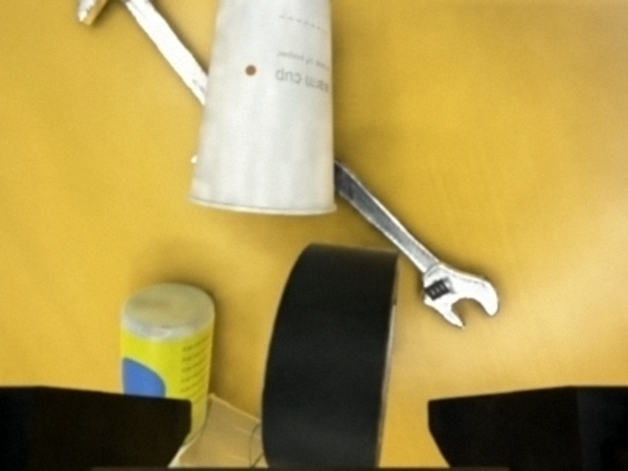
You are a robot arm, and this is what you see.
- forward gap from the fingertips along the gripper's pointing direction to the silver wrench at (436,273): 9.2 cm
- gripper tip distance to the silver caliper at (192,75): 21.8 cm
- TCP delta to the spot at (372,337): right: 2.5 cm, up: 2.5 cm, forward: 1.1 cm
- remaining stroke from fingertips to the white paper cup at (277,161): 2.9 cm
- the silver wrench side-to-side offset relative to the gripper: right: 7.9 cm
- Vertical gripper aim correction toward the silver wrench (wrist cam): up
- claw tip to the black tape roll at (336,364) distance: 2.1 cm
